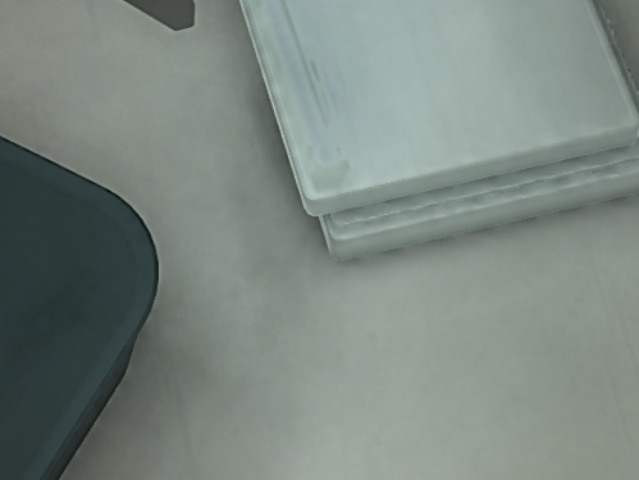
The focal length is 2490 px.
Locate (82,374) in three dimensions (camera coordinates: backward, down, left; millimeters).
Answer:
(-408, 22, 39)

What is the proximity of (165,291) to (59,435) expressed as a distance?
5.5 cm

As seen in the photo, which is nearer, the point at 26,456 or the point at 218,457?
the point at 26,456

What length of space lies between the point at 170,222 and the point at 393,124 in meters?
0.046

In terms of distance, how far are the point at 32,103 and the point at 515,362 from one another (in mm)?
104

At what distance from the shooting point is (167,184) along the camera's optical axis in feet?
1.506

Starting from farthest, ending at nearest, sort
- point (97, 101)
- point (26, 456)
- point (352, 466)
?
point (97, 101) → point (352, 466) → point (26, 456)

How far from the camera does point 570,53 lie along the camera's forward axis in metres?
0.445

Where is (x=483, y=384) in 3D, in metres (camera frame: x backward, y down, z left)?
(-0.439, 0.026, -0.029)

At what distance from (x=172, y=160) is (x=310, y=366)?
0.161 ft

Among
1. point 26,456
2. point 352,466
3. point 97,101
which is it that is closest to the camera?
point 26,456

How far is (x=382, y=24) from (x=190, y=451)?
0.084 meters

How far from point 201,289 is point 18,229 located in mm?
39

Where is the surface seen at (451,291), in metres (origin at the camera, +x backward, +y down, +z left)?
(-0.447, 0.009, -0.024)

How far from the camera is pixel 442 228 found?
0.448 m

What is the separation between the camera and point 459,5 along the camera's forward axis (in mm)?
450

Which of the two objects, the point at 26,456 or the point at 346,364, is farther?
the point at 346,364

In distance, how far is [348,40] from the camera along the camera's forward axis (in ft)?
1.471

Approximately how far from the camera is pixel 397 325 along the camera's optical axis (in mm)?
445

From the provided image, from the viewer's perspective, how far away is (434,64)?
0.445 m

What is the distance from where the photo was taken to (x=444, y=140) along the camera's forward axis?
17.27 inches

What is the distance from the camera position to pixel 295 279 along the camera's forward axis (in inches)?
17.70
